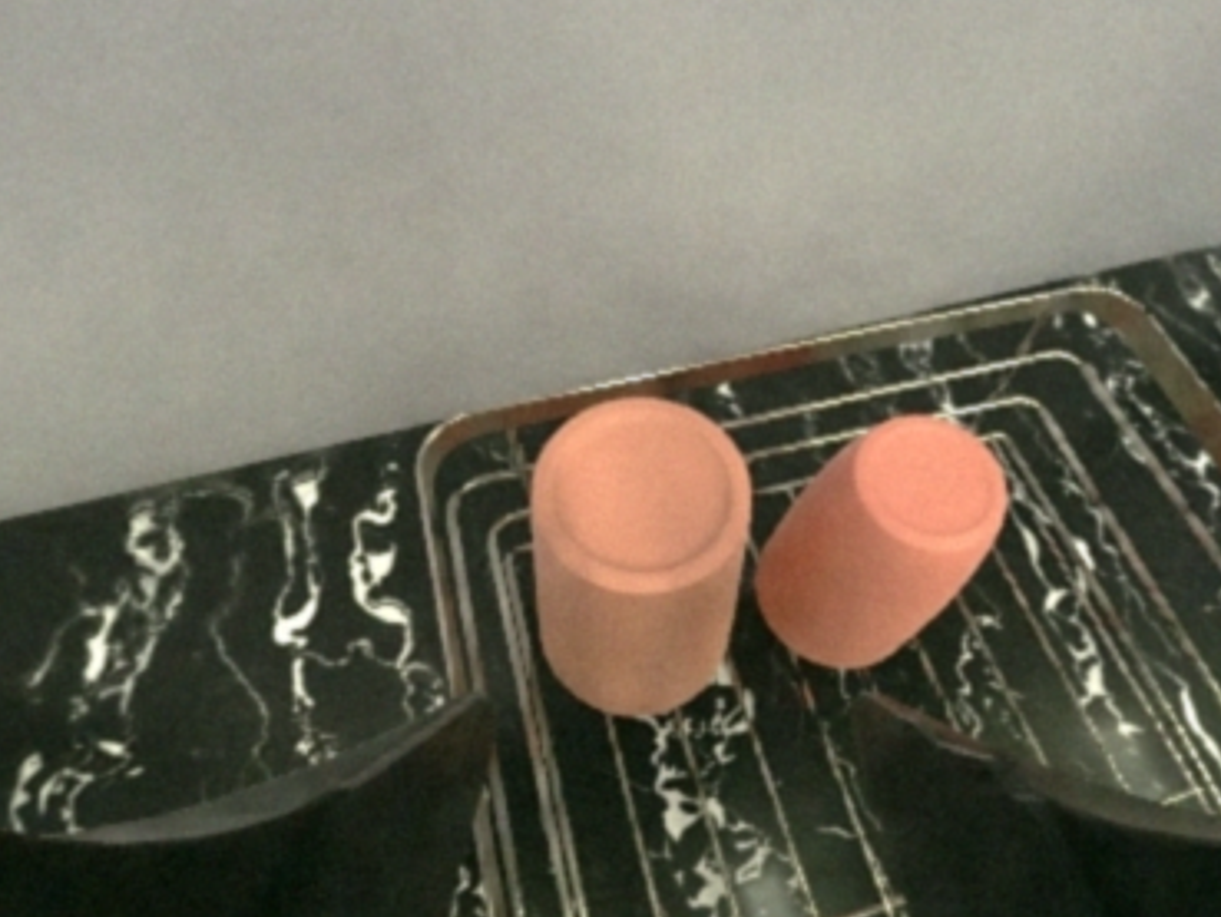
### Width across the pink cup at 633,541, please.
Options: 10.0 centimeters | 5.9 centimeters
5.9 centimeters

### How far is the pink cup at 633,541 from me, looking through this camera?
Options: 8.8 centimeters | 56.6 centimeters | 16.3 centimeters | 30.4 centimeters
16.3 centimeters

